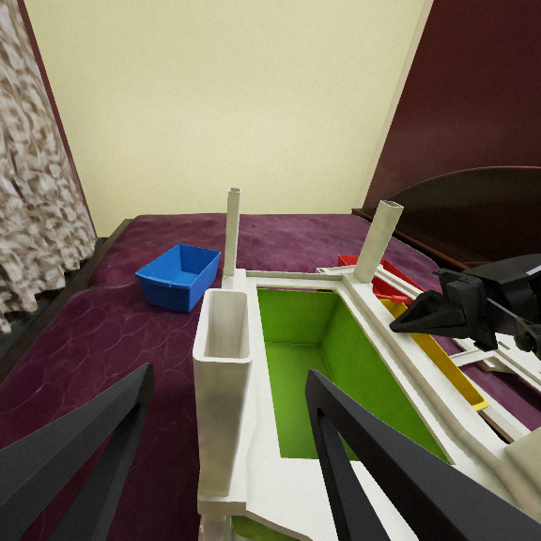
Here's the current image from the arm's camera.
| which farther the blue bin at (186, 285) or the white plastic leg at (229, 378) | blue bin |
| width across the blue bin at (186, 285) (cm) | 32.0 |
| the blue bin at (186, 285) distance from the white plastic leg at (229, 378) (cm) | 74.3 |
